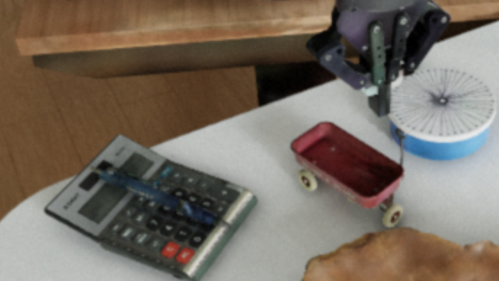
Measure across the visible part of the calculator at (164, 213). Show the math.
Real span ≈ 14.8 cm
Edge pixels: (76, 176), (228, 241)
Span in pixels = √((228 - 76)² + (241 - 176)²) = 165 px
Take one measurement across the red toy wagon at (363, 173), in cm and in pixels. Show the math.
Real span ≈ 8.8 cm
Edge pixels: (305, 168), (404, 178)
Span in pixels = √((404 - 305)² + (178 - 168)²) = 100 px
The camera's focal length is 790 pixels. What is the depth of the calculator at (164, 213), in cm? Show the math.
Depth = focal length · real span / span in pixels = 790 · 14.8 / 165 = 70.9 cm
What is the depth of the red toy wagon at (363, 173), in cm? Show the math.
Depth = focal length · real span / span in pixels = 790 · 8.8 / 100 = 69.5 cm
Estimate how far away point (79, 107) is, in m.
1.92
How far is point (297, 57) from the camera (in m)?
0.94
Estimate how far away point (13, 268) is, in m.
0.65
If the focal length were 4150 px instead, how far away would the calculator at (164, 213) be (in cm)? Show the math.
Depth = focal length · real span / span in pixels = 4150 · 14.8 / 165 = 372.2 cm
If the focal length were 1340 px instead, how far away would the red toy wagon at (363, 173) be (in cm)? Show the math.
Depth = focal length · real span / span in pixels = 1340 · 8.8 / 100 = 117.9 cm
